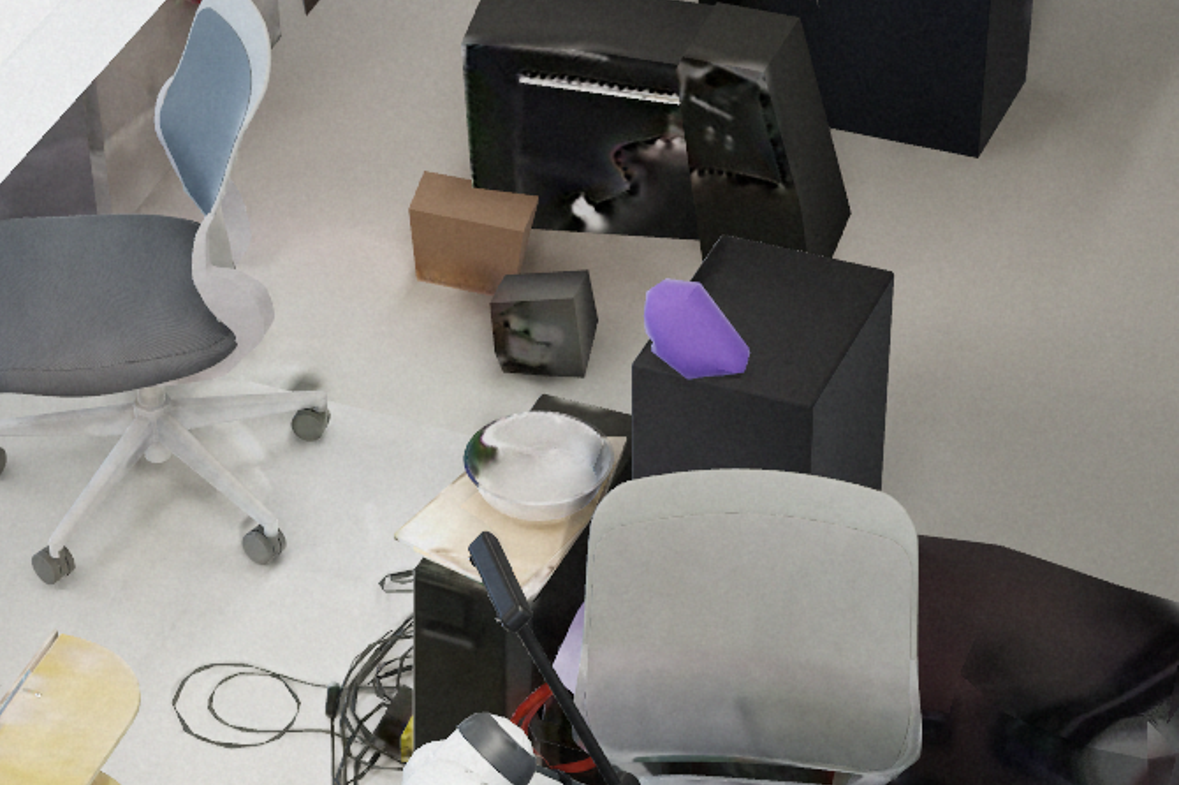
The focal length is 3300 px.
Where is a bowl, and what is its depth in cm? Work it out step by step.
Position in the image: (544, 467)
Endpoints: (464, 466), (611, 466)
Size in pixels = 611 − 464 = 147 px
Actual size ≈ 22.0 cm
Depth = focal length × actual size / size in pixels = 3300 × 22.0 / 147 = 493.9 cm
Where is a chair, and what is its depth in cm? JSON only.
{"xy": [74, 301], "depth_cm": 555.1}
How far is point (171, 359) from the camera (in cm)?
545.6
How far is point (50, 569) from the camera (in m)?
5.659
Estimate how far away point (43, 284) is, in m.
5.595
